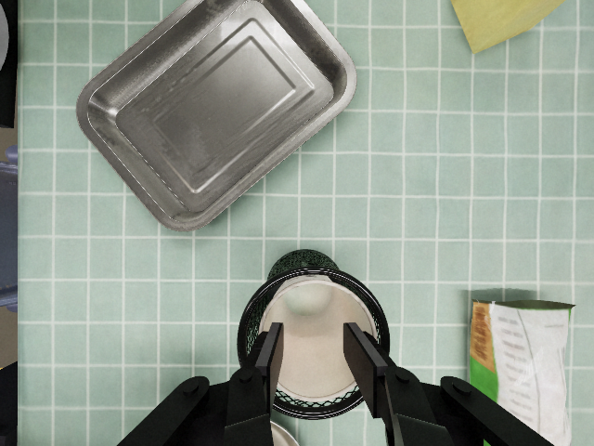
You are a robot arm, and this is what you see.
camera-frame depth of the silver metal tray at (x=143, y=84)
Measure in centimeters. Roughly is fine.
It's roughly 20 centimeters from the lens.
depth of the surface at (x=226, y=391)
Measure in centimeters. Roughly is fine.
It's roughly 7 centimeters from the lens.
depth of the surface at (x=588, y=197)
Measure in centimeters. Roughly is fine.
It's roughly 20 centimeters from the lens.
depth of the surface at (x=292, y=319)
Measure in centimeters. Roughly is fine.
It's roughly 18 centimeters from the lens.
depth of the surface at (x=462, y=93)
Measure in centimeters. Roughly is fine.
It's roughly 20 centimeters from the lens.
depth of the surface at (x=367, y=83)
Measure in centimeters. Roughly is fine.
It's roughly 20 centimeters from the lens.
